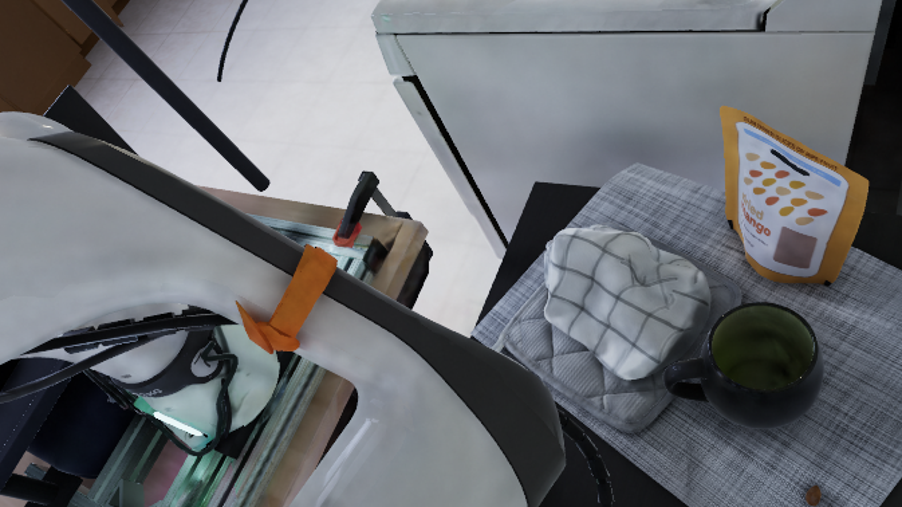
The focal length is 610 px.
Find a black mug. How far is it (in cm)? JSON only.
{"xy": [757, 356], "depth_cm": 62.9}
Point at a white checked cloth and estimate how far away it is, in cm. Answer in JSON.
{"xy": [657, 322], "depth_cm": 63.3}
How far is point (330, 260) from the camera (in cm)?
25.0
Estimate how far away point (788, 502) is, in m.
0.57
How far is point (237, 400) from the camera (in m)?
0.75
